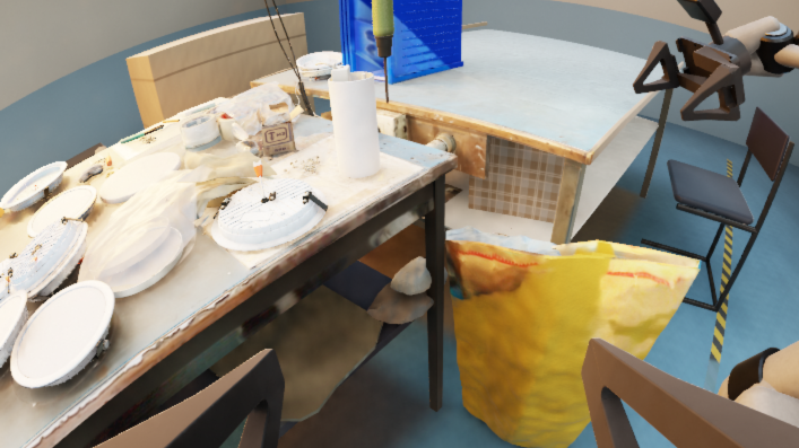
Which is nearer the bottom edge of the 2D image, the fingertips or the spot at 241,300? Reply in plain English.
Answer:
The fingertips are nearer the bottom of the 2D image than the spot at 241,300.
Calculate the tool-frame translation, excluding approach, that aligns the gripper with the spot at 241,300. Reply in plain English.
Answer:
You'd move 8.7 in left and 7.1 in down.
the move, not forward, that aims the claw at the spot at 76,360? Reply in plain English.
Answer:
Move 14.8 in left and 6.2 in down.
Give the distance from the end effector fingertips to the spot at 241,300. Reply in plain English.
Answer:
Around 16.6 in to the spot at 241,300.
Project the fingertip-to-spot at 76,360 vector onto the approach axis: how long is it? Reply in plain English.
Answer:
Approximately 6.2 in.
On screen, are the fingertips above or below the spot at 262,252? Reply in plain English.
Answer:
The fingertips appear below the spot at 262,252 in the image.
